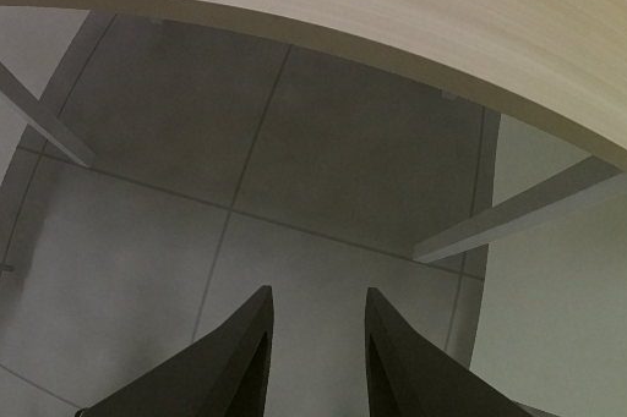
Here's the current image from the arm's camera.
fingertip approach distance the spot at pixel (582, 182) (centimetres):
25
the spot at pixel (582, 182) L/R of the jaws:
right
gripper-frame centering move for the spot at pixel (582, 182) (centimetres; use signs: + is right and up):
[28, -7]
